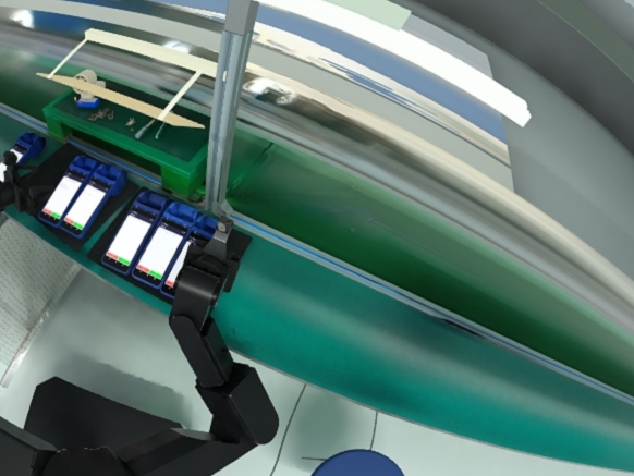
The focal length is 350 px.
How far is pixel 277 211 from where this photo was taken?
96.7 cm

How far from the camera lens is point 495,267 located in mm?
1099

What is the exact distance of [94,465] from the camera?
34.2cm

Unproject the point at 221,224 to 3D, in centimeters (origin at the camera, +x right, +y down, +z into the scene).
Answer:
(-16.0, -2.3, 57.2)

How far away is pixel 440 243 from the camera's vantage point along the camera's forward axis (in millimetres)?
1081

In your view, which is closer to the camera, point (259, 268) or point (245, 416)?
point (245, 416)

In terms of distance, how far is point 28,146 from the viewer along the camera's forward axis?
781mm

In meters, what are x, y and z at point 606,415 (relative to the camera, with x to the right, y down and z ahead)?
(1.089, 0.654, 0.866)

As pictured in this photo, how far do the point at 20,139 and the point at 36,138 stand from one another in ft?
0.228

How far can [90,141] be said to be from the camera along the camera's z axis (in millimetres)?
928

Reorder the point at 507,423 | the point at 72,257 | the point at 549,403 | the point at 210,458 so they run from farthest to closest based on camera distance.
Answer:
the point at 549,403 > the point at 507,423 > the point at 72,257 > the point at 210,458

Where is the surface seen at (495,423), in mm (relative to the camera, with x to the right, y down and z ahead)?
(483, 499, 766)

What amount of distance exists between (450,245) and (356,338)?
1.613 ft

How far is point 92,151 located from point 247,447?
3.053 ft

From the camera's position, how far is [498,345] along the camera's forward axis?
0.913 meters

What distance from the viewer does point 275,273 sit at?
85.2cm

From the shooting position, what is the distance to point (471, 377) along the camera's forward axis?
830 millimetres

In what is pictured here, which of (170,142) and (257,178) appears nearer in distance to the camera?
(170,142)

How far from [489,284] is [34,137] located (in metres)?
1.567

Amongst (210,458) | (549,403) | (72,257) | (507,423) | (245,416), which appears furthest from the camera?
(549,403)

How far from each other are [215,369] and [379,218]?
2.280ft

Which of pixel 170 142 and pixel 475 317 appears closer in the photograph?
pixel 170 142

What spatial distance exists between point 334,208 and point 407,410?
59.9 cm
